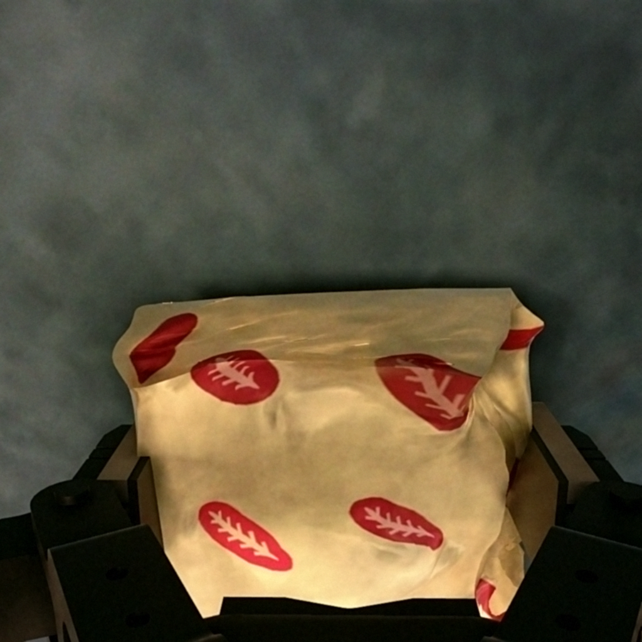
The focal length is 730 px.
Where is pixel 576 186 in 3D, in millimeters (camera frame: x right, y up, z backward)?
(48, 25, -139)

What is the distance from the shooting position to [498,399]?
127mm

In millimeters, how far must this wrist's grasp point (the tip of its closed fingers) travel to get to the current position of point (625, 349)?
64

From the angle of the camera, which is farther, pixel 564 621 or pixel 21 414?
pixel 21 414

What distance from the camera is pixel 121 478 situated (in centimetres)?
11.8

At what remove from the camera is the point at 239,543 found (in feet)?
0.45

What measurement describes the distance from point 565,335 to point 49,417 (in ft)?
0.37

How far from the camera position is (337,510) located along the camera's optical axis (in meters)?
0.14

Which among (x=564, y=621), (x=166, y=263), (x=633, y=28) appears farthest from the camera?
(x=166, y=263)

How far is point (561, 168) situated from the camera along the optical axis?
13.7 cm

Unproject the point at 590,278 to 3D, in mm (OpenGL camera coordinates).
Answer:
(55, 9, -149)

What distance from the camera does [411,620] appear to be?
0.278 ft

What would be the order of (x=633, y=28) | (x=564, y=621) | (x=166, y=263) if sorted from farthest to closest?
(x=166, y=263)
(x=633, y=28)
(x=564, y=621)

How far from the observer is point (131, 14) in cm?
12.2

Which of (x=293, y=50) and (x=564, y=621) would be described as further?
(x=293, y=50)

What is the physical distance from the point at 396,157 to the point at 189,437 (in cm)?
6.3

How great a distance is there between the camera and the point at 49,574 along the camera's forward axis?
94 mm

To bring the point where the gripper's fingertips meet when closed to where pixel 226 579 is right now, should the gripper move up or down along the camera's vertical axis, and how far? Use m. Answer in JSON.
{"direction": "down", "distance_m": 0.024}

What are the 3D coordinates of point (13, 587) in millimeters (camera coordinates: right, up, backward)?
(-44, -38, -105)

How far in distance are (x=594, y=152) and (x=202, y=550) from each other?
0.10 metres

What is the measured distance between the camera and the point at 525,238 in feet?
0.47

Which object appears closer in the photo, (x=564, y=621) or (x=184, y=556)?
(x=564, y=621)

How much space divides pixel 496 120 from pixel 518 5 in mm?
19

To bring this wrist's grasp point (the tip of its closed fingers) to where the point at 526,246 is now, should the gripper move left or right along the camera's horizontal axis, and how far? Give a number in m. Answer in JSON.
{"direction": "right", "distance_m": 0.036}

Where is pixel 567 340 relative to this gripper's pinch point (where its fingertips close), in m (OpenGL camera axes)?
(0.048, 0.022, -0.001)

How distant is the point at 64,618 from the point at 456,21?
0.11 m

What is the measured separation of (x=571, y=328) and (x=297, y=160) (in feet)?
0.22
